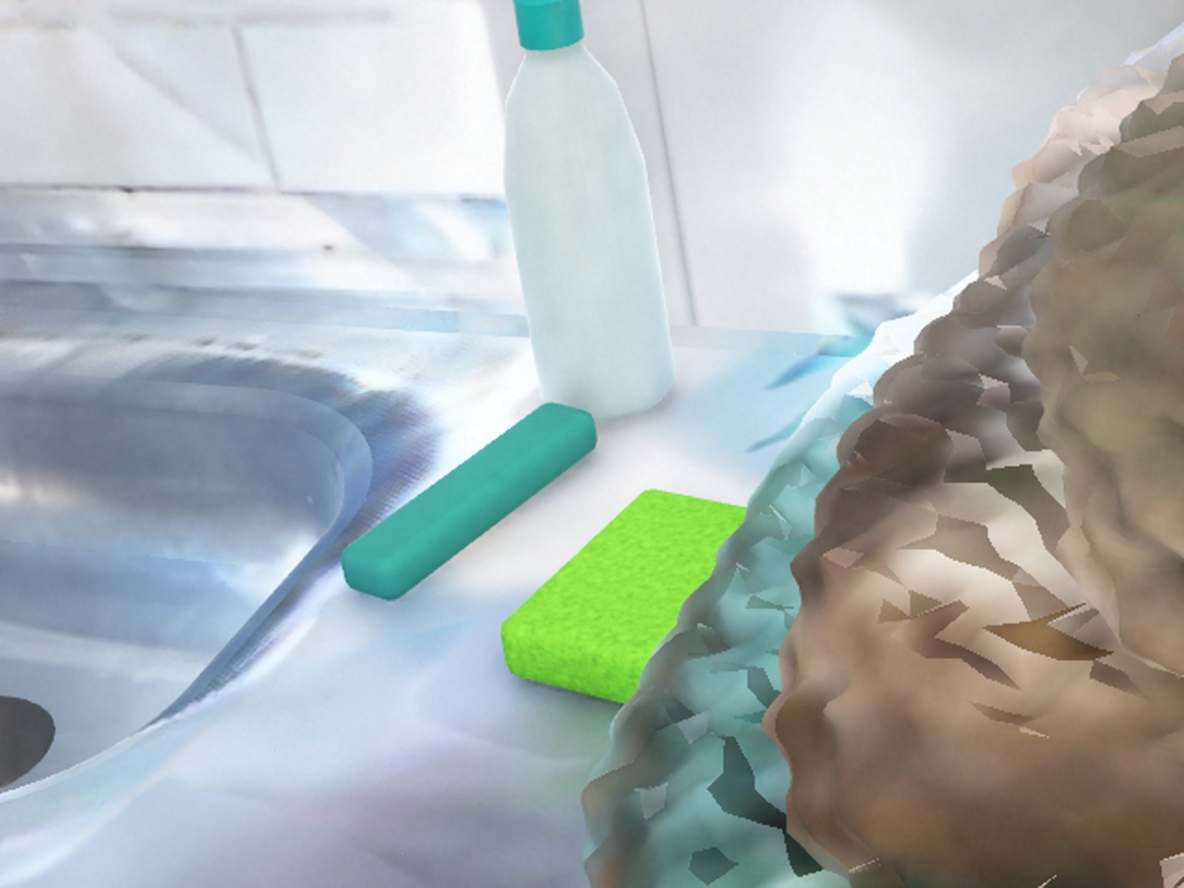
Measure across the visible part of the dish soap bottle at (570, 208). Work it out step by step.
Physical size ≈ 6.1 cm
Opposite edges: (509, 218), (649, 197)
Size in pixels = √((649 − 509)² + (218 − 197)²) = 142 px
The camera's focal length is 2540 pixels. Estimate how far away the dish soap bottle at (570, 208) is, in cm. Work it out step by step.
Distance = focal length × physical size ÷ size in pixels = 2540 × 6.1 ÷ 142 = 109.1 cm
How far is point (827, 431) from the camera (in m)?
0.913
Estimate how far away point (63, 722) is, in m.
1.180
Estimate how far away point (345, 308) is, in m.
1.257
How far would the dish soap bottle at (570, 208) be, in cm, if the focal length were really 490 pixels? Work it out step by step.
Distance = focal length × physical size ÷ size in pixels = 490 × 6.1 ÷ 142 = 21.0 cm
